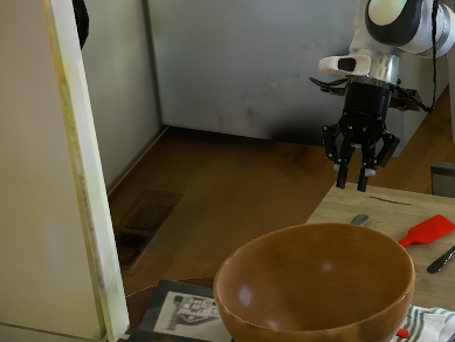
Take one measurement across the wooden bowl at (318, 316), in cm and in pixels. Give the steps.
Real size ≈ 28.0 cm
Edges: (215, 299), (411, 299)
Size in pixels = 411 − 215 = 196 px
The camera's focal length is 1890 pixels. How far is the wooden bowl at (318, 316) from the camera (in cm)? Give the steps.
Distance from the camera = focal length × real size ÷ size in pixels = 1890 × 28.0 ÷ 196 = 270.0 cm
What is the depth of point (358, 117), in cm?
312.9
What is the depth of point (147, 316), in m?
2.766
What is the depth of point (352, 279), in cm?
273.7
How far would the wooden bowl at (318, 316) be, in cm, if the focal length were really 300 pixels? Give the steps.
Distance from the camera = focal length × real size ÷ size in pixels = 300 × 28.0 ÷ 196 = 42.9 cm
